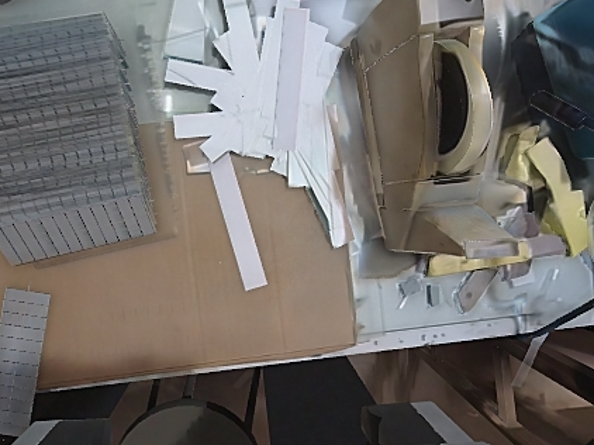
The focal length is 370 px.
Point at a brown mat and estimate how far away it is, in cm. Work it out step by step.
Position in the image: (155, 304)
Endpoints: (142, 123), (171, 371)
Span in pixels = sqrt((171 - 142)^2 + (371 - 123)^2) = 250 px
Physical span ≈ 22.5 cm
Depth = focal length * physical span / span in pixels = 370 * 22.5 / 250 = 33.3 cm
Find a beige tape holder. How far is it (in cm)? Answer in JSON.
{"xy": [384, 93], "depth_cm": 30.1}
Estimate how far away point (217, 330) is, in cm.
33.5
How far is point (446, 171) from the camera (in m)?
0.268
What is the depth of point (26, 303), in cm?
32.8
